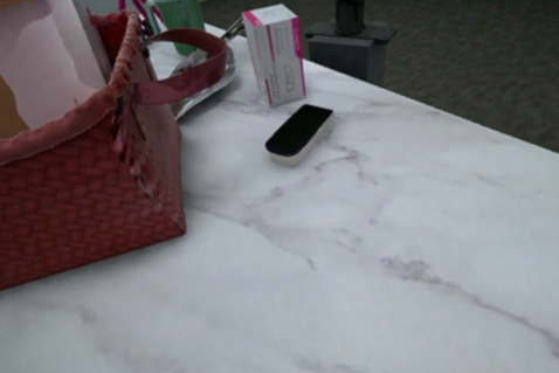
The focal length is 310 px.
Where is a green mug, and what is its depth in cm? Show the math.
Location: (176, 5)
Edges: (149, 20), (199, 7)
Apparent size = √((199 - 149)² + (20 - 7)²) = 52 px
Actual size ≈ 11.4 cm
Depth = focal length · actual size / apparent size = 310 · 11.4 / 52 = 68.0 cm
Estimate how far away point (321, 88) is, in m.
0.55
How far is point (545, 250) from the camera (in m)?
0.30
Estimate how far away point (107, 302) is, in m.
0.31
